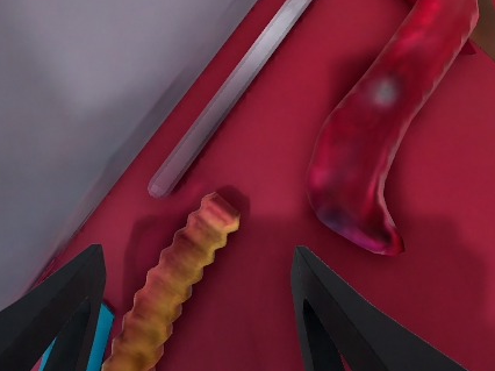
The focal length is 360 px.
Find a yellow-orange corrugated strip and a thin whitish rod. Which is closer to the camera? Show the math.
Yellow-orange corrugated strip: pixel (148, 313), depth ≈ 10.8 cm
Thin whitish rod: pixel (232, 88), depth ≈ 13.0 cm
Compare the depths: 10.8 < 13.0
Closer: yellow-orange corrugated strip
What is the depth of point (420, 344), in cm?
6.1
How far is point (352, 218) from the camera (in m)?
0.120
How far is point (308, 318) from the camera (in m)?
0.096
